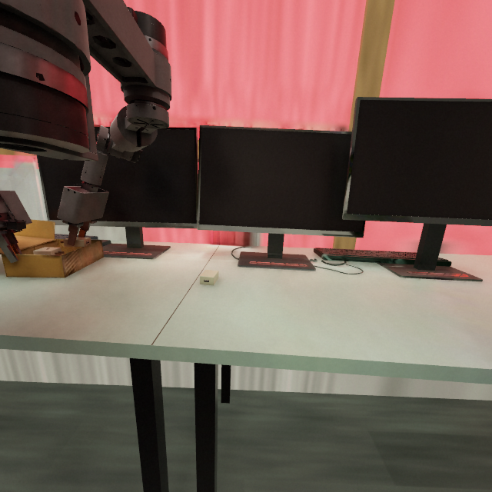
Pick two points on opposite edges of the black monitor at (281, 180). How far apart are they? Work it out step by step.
Real size: about 40.0 cm
Edge pixels: (278, 268), (284, 129)
Apparent size = sqrt((284 - 278)^2 + (268 - 129)^2) = 139 px
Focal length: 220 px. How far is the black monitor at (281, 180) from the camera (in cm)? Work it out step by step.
Distance from the camera = focal length * real size / apparent size = 220 * 40.0 / 139 = 63.3 cm
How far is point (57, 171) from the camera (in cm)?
70.7
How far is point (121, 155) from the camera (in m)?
0.608
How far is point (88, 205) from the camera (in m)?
0.599
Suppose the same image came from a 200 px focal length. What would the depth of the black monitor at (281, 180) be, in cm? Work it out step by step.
Distance from the camera = focal length * real size / apparent size = 200 * 40.0 / 139 = 57.6 cm
